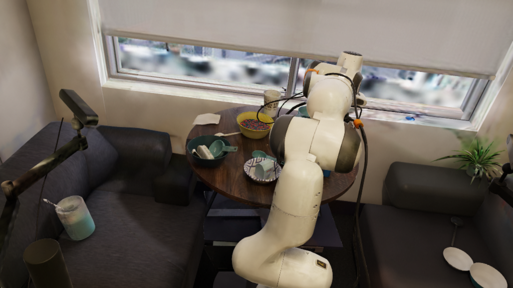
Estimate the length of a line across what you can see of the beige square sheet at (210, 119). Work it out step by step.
Real span ≈ 12.1 cm
Edge pixels: (195, 119), (219, 119)
Apparent span = 219 - 195 = 24 px
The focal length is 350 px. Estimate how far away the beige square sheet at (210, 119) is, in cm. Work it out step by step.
Depth = focal length * real span / apparent span = 350 * 12.1 / 24 = 176.5 cm
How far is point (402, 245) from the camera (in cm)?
202.6
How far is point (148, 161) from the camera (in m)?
2.021
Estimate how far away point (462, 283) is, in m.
1.846
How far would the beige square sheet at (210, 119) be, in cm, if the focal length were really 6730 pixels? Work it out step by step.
Depth = focal length * real span / apparent span = 6730 * 12.1 / 24 = 3393.0 cm
